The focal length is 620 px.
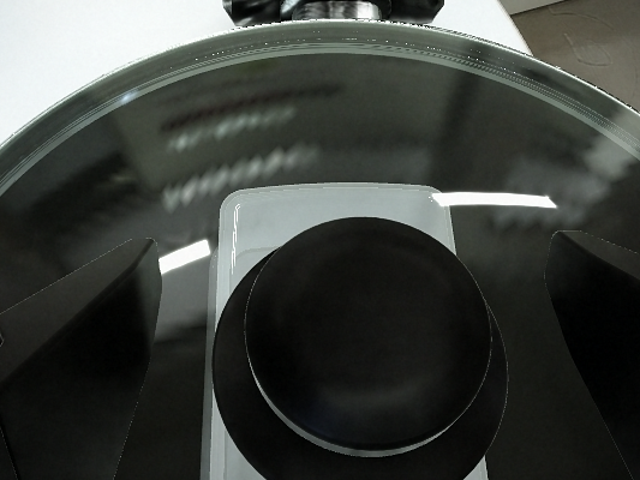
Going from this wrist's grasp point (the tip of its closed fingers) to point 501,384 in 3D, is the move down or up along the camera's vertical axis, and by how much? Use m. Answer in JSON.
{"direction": "down", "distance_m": 0.025}

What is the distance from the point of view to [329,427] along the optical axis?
0.10 m

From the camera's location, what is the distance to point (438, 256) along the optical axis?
0.379 feet

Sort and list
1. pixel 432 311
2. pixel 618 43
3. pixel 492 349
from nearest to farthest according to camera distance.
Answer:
pixel 432 311 → pixel 492 349 → pixel 618 43

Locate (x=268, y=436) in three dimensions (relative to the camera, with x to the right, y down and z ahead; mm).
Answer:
(-10, 37, 118)

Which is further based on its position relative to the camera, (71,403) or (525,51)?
(525,51)

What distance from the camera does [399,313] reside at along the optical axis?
4.21 inches

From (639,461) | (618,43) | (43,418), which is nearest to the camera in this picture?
(43,418)

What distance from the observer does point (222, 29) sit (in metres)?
0.35

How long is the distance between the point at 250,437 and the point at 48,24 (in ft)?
1.02

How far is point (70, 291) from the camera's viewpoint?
83 millimetres

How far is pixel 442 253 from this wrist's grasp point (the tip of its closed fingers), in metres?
0.02

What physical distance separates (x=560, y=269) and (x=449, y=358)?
0.02 m

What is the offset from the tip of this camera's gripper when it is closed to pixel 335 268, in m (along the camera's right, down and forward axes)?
(-0.003, 0.001, 0.000)

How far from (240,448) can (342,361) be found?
3.2cm

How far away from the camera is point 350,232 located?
11.7cm

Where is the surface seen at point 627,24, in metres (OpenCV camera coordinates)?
(0.639, -0.448, 1.324)

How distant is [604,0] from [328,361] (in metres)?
1.49

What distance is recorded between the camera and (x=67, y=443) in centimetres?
7.4

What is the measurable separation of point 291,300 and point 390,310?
0.68 inches

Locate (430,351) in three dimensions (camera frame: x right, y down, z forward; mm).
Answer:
(18, 19, 105)

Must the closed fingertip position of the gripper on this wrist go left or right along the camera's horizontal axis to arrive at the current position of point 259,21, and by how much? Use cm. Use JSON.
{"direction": "left", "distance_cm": 2.9}

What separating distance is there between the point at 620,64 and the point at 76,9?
1.21 metres

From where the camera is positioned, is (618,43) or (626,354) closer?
(626,354)

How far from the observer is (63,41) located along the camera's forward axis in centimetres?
34.3

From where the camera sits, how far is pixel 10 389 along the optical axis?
0.06 m

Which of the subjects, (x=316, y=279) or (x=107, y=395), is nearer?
(x=107, y=395)
